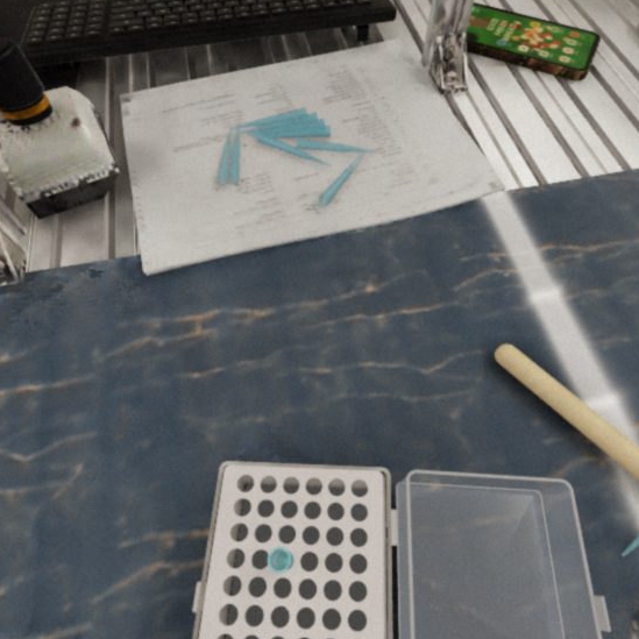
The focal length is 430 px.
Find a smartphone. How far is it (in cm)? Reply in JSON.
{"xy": [484, 22], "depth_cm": 45.3}
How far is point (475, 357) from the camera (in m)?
0.291
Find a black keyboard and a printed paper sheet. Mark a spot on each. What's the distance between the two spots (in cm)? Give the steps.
Black keyboard: pixel (203, 9), depth ≈ 42.6 cm
Printed paper sheet: pixel (201, 112), depth ≈ 39.8 cm
Difference in the image plane ≈ 11.9 cm
Depth difference = 42.6 - 39.8 = 2.8 cm
Distance = sqrt(difference in the image plane^2 + depth difference^2) = sqrt(11.9^2 + 2.8^2) = 12.2 cm
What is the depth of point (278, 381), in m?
0.283
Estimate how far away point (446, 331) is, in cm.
30.0
